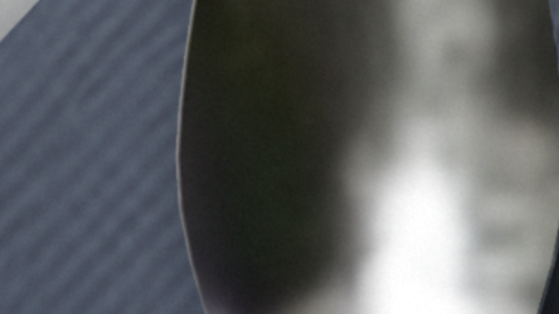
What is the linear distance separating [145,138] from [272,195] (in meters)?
0.048

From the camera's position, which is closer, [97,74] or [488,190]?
[488,190]

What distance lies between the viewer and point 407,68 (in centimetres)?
9.0

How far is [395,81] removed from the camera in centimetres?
9.0

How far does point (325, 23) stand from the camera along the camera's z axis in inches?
3.56

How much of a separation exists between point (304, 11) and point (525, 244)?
0.026 metres

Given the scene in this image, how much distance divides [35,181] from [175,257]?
0.020 metres

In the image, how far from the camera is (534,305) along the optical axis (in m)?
0.082

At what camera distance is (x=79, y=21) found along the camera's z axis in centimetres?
13.4

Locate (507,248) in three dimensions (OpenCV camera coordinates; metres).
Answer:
(0.018, 0.007, 0.085)

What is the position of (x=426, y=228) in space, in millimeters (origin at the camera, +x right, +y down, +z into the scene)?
(12, 6, 88)

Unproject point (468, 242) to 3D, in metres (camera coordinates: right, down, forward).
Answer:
(0.015, 0.007, 0.086)

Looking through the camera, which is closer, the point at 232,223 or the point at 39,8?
the point at 232,223

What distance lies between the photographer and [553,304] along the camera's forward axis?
0.418 ft

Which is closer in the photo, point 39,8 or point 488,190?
point 488,190

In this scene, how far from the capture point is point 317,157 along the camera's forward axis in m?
0.089

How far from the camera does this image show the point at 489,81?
0.288 feet

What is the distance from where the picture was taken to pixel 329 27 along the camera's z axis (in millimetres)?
90
